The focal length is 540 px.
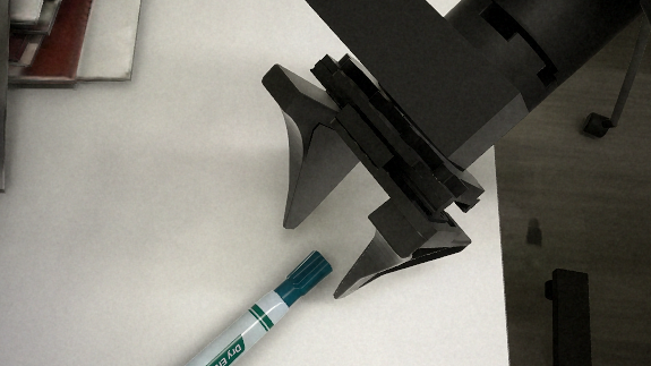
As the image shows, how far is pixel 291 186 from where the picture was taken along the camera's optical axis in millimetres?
291

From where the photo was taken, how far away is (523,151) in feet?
4.505

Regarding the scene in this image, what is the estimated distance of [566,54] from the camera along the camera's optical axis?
0.213 meters

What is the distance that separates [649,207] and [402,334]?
124.2 cm

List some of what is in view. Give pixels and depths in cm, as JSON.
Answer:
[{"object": "magazine", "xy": [36, 40], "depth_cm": 38.5}, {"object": "dry erase marker", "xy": [229, 352], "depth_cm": 30.1}]

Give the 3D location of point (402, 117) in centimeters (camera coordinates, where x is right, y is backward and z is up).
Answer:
(3.1, -21.7, 2.6)

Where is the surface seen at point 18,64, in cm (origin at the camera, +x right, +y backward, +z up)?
(-21.3, -37.9, 8.2)

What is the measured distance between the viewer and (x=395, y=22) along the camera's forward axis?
0.509 ft

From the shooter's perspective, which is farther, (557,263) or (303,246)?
(557,263)

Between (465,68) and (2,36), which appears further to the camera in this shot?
(2,36)

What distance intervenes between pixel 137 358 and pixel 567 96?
1.408m

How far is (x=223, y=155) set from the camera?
37.3cm

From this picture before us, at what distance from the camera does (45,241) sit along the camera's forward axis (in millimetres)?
343

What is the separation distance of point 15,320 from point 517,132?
4.238ft

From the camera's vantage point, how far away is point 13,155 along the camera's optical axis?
0.368 meters

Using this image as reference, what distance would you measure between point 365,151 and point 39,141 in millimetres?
269

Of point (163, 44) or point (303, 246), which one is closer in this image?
point (303, 246)

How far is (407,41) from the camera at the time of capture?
0.502ft
